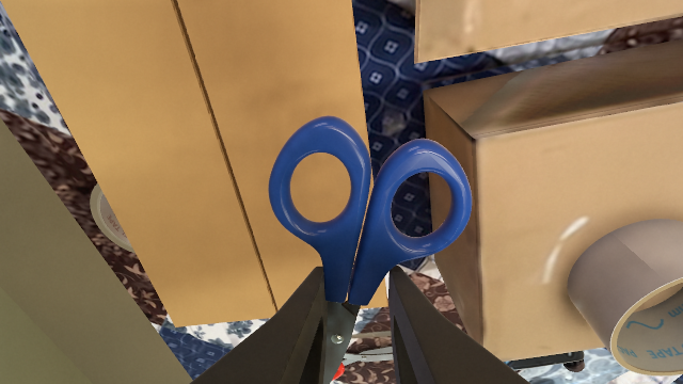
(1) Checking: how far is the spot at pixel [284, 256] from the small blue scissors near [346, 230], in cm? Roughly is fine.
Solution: Approximately 13 centimetres.
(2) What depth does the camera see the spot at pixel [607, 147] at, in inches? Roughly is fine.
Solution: Approximately 7 inches.
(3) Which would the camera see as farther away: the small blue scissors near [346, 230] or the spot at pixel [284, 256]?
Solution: The spot at pixel [284, 256].
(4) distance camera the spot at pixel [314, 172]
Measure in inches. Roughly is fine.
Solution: Approximately 8 inches.
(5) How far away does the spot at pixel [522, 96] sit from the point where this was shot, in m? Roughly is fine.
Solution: Approximately 0.23 metres.
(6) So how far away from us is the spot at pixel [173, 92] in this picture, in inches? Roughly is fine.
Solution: Approximately 7 inches.
